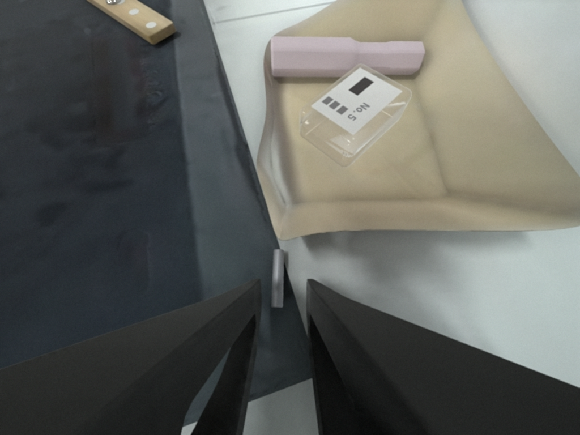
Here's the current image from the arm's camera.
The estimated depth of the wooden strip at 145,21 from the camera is 0.172 m.
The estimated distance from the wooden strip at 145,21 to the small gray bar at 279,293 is 0.233 m.
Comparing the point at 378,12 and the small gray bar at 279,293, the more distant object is the point at 378,12.
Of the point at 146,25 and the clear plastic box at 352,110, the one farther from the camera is the point at 146,25.
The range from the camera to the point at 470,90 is 0.124 m.
